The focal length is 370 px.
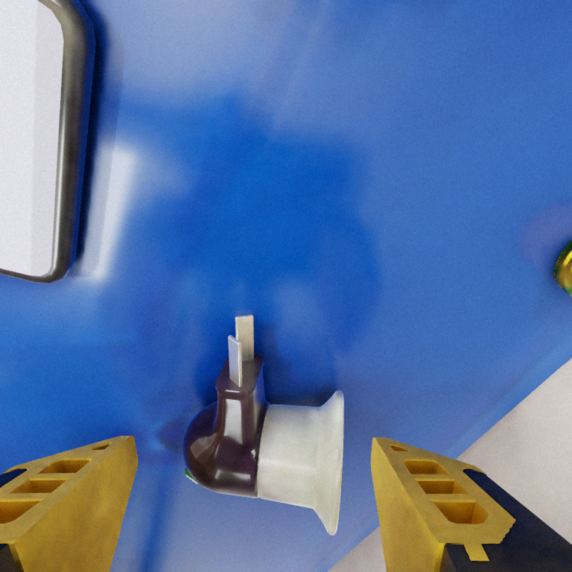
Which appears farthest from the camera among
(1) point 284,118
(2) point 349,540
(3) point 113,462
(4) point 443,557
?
(2) point 349,540

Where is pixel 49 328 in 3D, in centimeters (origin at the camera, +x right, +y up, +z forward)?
(-8.2, -1.5, 12.9)

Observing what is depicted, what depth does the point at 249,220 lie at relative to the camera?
0.369 ft

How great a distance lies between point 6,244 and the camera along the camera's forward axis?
0.329ft

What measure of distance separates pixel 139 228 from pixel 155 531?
19.0 centimetres

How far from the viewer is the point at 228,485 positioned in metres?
0.129

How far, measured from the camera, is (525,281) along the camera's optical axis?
0.439 ft

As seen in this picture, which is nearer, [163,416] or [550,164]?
[550,164]

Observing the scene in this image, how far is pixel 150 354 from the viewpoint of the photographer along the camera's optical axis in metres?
0.139

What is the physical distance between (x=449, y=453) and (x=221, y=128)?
18.9 centimetres

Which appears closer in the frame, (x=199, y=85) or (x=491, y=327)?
(x=199, y=85)

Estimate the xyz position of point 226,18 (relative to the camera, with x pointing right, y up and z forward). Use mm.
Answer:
(-14, 61, 85)

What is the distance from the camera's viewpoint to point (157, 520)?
20.7 cm

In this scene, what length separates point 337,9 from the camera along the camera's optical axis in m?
0.086

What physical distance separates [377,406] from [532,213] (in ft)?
0.322

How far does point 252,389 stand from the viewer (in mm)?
122

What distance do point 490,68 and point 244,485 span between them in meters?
0.145
